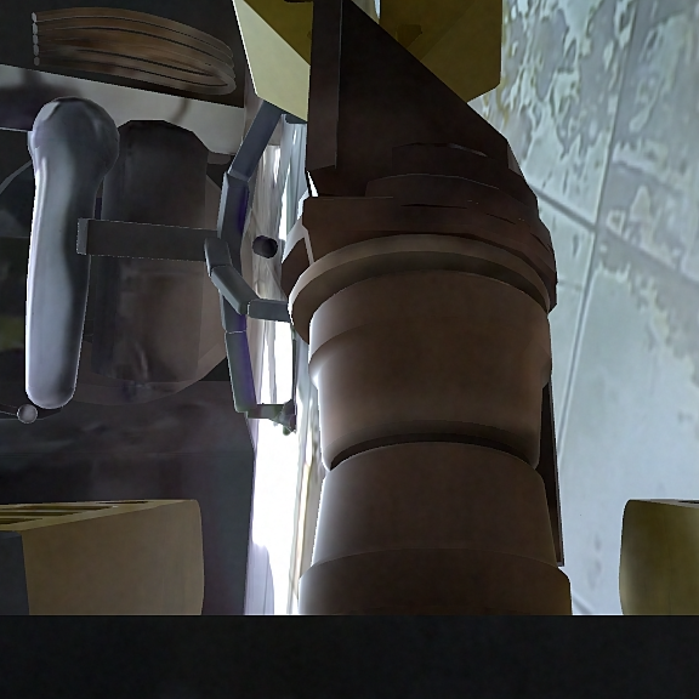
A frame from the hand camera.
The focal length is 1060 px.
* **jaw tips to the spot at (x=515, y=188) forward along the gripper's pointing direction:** 0.9 inches
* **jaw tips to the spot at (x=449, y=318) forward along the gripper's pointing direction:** 0.2 inches
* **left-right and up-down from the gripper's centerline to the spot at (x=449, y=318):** 0.2 inches to the right, 1.2 inches up
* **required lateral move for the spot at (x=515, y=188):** right
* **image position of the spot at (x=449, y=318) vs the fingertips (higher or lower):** higher
